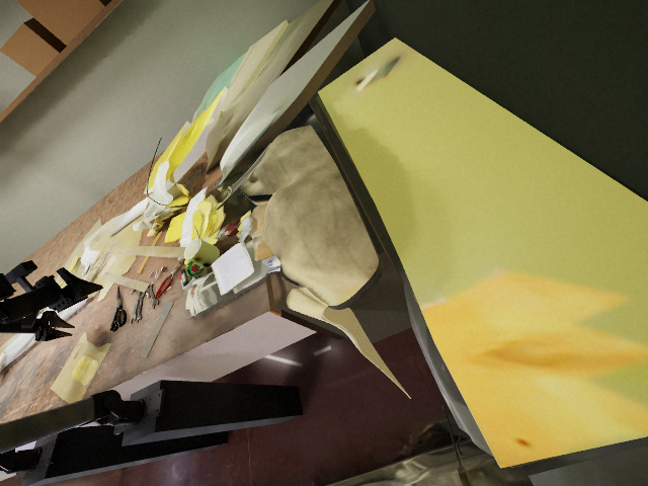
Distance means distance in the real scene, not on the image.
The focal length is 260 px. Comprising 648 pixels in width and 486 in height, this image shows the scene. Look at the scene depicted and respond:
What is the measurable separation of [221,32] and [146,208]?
49.79 inches

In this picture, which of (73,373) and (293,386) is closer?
(73,373)

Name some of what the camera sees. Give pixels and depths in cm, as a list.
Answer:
- long flat strip (151, 251): 122.5 cm
- newspaper (206, 294): 88.0 cm
- spiral notepad (236, 272): 85.4 cm
- draped tan sheet (327, 265): 66.5 cm

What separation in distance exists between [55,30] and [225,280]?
1715 mm

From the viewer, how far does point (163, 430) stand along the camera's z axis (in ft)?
2.476

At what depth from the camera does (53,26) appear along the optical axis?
4.360ft

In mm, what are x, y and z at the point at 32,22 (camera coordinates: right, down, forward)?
(-1534, -1161, 1345)

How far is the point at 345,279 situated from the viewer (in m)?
0.639

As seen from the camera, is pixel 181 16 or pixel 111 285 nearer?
pixel 111 285

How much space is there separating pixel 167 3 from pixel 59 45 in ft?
2.114

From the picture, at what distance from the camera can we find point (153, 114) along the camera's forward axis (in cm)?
195.5

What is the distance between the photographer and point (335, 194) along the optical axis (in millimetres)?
720

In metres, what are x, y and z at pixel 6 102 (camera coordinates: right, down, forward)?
(-2.099, -0.927, 1.687)

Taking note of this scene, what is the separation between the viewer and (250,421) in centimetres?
106.2

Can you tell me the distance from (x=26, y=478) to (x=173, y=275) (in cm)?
82.0

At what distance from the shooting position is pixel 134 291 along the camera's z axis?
3.715 ft

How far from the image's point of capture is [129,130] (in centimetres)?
199.1

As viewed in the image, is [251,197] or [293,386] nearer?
[251,197]
